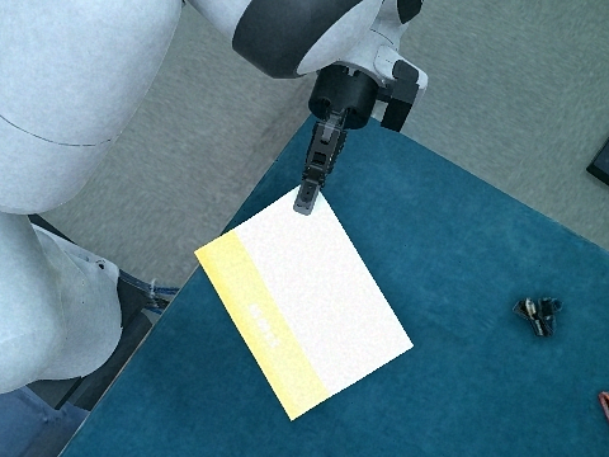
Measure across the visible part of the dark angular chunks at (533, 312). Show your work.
Physical span ~ 5.2 cm
Edges: (514, 307), (555, 319)
Span in pixels = sqrt((555 - 514)**2 + (319 - 307)**2) = 43 px
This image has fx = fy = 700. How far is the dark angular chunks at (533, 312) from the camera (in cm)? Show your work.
Distance = focal length * physical span / span in pixels = 700 * 5.2 / 43 = 84.7 cm
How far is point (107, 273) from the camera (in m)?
0.879
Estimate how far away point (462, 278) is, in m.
0.899
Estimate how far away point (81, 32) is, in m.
0.351
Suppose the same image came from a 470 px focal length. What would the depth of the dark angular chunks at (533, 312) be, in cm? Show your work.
Distance = focal length * physical span / span in pixels = 470 * 5.2 / 43 = 56.8 cm
